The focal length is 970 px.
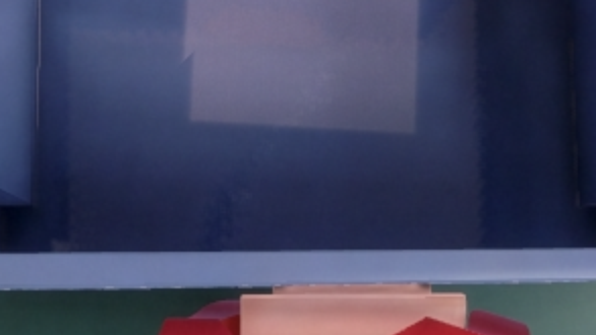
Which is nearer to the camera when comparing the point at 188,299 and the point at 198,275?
the point at 198,275

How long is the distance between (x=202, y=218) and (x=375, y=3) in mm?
55

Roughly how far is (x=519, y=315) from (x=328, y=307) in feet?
0.221

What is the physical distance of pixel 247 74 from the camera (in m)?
0.189

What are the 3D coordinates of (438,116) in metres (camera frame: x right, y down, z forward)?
(0.028, -0.010, 0.193)

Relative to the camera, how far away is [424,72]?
194mm

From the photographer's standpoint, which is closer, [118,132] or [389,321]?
[389,321]

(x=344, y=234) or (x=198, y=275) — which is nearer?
(x=198, y=275)

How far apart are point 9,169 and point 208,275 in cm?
5.7

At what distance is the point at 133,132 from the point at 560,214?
3.39 inches

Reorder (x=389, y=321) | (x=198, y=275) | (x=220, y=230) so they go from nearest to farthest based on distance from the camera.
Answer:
(x=198, y=275) < (x=389, y=321) < (x=220, y=230)

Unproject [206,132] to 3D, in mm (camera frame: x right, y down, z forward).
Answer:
(-17, -7, 187)

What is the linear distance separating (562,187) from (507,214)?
1.3 centimetres

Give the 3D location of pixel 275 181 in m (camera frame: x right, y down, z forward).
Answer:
(-0.004, 0.003, 0.187)

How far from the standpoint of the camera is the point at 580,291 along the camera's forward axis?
0.203m

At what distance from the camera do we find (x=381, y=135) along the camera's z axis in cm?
19.1

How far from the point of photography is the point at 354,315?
14.9 centimetres

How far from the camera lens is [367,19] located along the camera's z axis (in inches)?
7.64

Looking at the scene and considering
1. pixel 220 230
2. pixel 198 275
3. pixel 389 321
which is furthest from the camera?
pixel 220 230

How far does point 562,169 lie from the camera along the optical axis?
19.5cm

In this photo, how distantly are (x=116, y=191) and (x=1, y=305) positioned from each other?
32mm

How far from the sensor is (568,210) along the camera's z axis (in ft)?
0.636

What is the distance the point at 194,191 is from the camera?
18.5 centimetres
